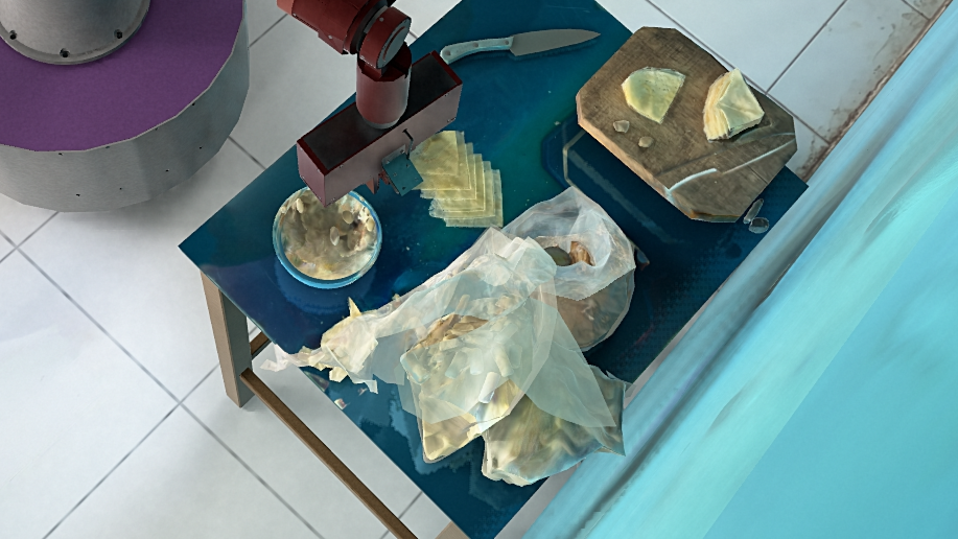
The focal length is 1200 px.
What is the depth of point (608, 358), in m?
1.357
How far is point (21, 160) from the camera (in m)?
1.867
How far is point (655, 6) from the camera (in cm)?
247.3
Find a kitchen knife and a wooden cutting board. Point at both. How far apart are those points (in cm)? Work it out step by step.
Kitchen knife: pixel (450, 51), depth ≈ 148.2 cm
Wooden cutting board: pixel (723, 166), depth ≈ 141.6 cm
Gap across the image ≈ 35.1 cm
Depth gap = 148.2 - 141.6 = 6.6 cm
Total distance = √(gap across the image² + depth gap²) = √(35.1² + 6.6²) = 35.7 cm
